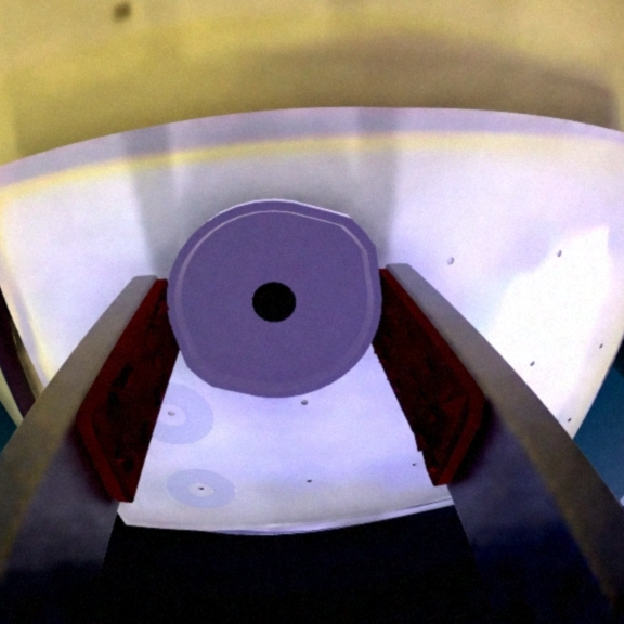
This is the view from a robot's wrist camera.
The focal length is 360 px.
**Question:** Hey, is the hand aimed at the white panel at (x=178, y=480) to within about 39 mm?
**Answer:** No

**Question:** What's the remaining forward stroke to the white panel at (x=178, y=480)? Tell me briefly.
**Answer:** Approx. 15 mm.

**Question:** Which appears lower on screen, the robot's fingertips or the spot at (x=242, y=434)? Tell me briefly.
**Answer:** In the camera image, the spot at (x=242, y=434) appears lower than the robot's fingertips.

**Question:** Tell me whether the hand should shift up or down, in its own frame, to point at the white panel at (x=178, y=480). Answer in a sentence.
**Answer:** It's down in the gripper's frame.

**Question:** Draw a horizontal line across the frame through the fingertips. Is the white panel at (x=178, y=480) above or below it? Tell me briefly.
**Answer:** The white panel at (x=178, y=480) appears below the fingertips in the frame.

